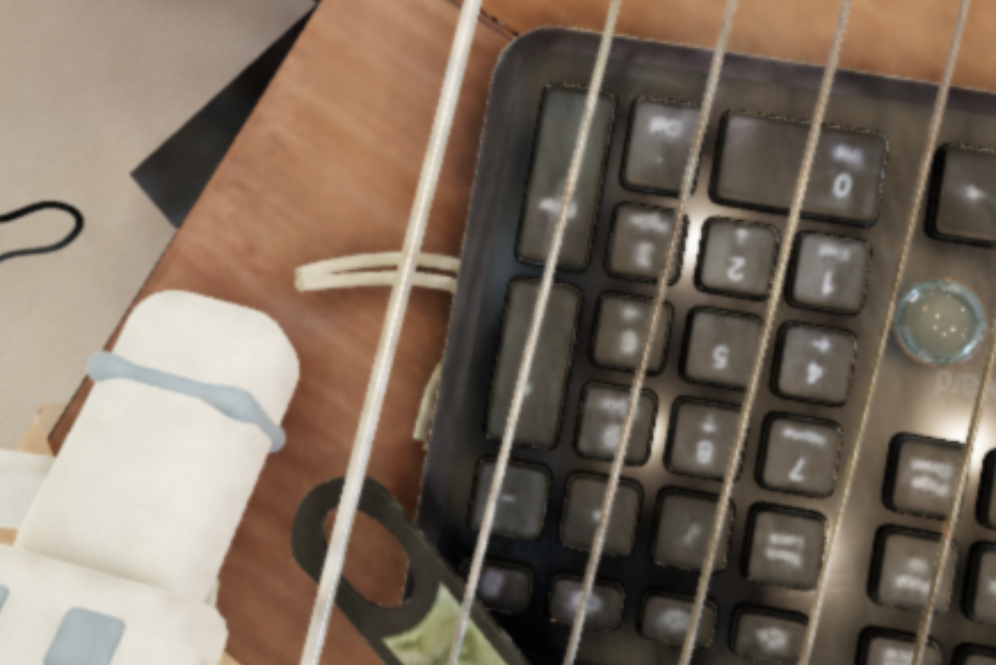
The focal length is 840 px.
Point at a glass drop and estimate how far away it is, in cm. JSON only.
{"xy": [953, 323], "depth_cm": 16.2}
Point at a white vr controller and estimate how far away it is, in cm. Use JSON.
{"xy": [103, 545], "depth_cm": 14.6}
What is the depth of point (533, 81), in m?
0.18
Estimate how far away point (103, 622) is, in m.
0.13
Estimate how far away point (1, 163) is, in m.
0.99
